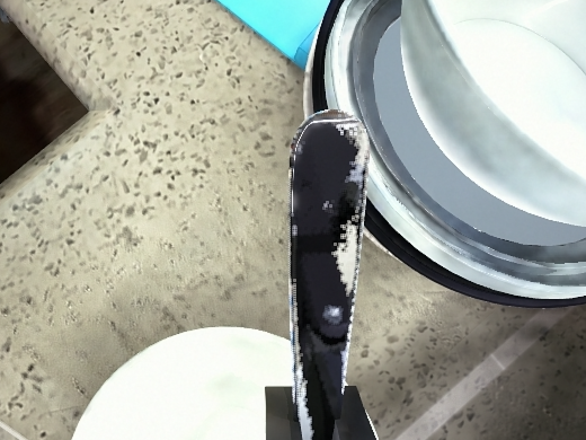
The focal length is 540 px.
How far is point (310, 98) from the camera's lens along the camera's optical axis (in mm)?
253

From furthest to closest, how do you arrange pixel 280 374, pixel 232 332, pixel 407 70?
pixel 280 374, pixel 232 332, pixel 407 70

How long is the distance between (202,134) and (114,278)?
0.290 feet

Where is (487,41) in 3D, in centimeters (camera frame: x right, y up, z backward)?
(8.2, 7.6, -23.1)

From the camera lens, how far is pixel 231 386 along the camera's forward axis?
260mm

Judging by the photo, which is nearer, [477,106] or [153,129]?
[477,106]

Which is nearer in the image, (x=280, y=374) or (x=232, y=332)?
(x=232, y=332)

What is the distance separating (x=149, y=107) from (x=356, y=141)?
22.2cm

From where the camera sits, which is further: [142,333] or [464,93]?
[142,333]

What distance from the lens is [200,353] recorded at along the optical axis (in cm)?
23.1

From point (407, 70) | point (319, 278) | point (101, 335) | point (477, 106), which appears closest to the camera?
point (319, 278)

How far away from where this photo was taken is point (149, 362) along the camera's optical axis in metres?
0.219

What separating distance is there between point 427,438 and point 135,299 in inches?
6.48

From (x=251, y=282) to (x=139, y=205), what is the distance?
0.236 feet

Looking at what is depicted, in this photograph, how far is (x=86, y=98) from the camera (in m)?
0.290

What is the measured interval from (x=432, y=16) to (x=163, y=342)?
0.502ft

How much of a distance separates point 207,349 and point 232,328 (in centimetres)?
2.1

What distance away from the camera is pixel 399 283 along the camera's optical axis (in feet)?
0.923

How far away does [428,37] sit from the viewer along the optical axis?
156 millimetres

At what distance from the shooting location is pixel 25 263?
0.905 feet

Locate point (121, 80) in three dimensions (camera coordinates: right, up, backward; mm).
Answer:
(-93, 75, -287)

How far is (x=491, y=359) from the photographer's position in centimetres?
27.9

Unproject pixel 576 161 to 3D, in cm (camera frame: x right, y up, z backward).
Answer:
(7.2, 1.5, -13.9)
